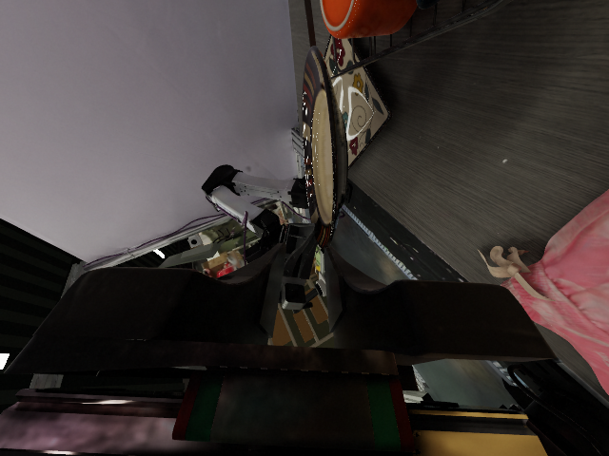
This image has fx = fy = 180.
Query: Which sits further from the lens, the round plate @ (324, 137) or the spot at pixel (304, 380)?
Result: It's the round plate @ (324, 137).
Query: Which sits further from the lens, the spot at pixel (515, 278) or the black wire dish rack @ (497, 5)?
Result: It's the spot at pixel (515, 278).
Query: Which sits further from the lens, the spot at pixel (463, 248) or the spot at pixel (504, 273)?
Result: It's the spot at pixel (463, 248).
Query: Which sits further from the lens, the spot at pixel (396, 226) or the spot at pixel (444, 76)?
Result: It's the spot at pixel (396, 226).
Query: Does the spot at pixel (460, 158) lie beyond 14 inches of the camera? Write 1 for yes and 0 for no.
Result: 0
